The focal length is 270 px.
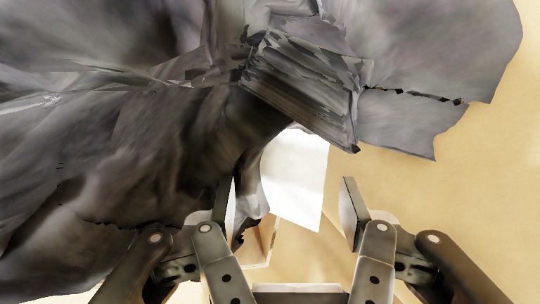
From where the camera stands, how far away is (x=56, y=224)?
12.0 centimetres

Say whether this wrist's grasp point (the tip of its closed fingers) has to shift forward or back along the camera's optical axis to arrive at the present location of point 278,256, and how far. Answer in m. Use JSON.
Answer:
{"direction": "forward", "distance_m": 0.126}

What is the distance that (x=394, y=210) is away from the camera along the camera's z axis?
153 mm

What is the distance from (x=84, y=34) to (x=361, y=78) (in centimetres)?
10.1

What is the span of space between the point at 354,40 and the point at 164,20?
7.7cm

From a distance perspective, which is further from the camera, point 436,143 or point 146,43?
point 436,143

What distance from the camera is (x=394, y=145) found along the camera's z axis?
0.433 ft

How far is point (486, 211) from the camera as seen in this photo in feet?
0.37

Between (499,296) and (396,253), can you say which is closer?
(499,296)

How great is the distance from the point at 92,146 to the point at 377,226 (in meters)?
0.12

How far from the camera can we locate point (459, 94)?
0.360ft

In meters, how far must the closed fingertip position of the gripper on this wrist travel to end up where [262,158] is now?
0.03

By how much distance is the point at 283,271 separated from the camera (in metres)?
0.28

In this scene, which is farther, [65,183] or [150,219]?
[150,219]

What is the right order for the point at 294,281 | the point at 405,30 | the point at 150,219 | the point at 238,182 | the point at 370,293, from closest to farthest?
1. the point at 370,293
2. the point at 405,30
3. the point at 150,219
4. the point at 238,182
5. the point at 294,281

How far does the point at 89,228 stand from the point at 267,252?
0.512 ft

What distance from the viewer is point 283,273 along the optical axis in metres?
0.28

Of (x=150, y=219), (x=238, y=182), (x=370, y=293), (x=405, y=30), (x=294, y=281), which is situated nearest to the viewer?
(x=370, y=293)

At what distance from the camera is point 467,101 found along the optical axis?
0.11 meters

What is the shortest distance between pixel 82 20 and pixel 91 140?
0.04 meters

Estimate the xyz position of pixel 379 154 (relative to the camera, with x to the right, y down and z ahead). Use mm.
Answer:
(62, 1, 157)

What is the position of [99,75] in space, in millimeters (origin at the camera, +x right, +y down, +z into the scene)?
(-57, -25, 91)

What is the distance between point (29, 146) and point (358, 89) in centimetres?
12.4

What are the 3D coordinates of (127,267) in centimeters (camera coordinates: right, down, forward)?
(-5.0, 4.1, 9.7)

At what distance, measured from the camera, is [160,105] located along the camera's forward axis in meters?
0.12

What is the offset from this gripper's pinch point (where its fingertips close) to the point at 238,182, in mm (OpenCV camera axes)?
(-31, 0, 11)

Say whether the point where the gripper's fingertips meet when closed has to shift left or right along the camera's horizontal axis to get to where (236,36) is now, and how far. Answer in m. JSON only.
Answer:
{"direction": "left", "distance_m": 0.025}
